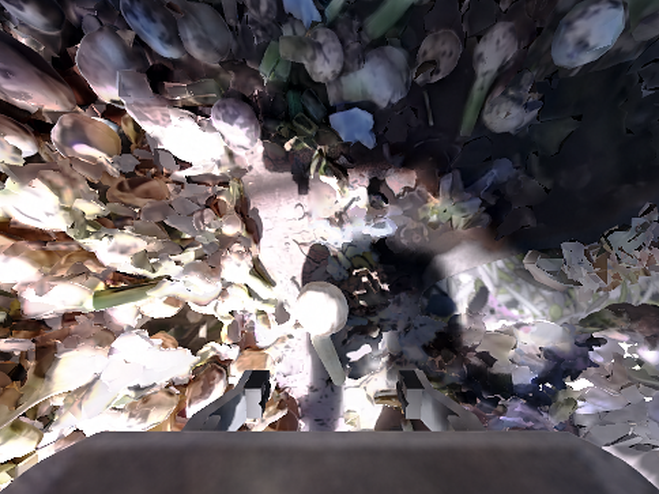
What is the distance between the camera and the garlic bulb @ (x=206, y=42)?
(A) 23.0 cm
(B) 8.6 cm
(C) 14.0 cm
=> (A) 23.0 cm
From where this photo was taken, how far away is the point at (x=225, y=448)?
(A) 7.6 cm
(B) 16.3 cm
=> (A) 7.6 cm
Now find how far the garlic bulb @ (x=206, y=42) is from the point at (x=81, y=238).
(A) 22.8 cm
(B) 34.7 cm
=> (A) 22.8 cm
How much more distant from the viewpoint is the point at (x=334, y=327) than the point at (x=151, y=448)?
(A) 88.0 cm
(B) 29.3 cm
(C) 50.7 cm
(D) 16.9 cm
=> (D) 16.9 cm
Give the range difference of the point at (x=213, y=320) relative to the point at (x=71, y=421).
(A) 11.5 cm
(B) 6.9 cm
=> (A) 11.5 cm
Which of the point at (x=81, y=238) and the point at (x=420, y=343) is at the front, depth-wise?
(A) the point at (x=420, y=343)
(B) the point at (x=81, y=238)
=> (B) the point at (x=81, y=238)
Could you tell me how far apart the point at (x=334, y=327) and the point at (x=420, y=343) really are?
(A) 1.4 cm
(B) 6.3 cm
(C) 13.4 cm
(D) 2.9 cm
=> (C) 13.4 cm
